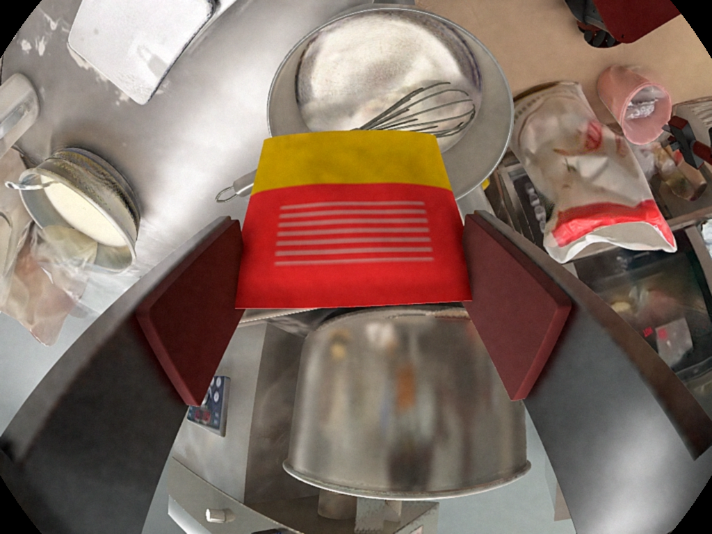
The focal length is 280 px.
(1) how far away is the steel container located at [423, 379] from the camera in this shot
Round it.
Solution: ~21 cm
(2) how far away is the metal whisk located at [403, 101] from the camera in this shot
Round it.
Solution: ~18 cm
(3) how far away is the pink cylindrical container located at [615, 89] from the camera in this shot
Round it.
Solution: ~56 cm
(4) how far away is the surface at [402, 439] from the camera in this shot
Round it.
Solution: ~19 cm
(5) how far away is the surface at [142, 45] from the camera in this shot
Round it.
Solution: ~13 cm
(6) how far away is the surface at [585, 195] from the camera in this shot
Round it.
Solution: ~51 cm
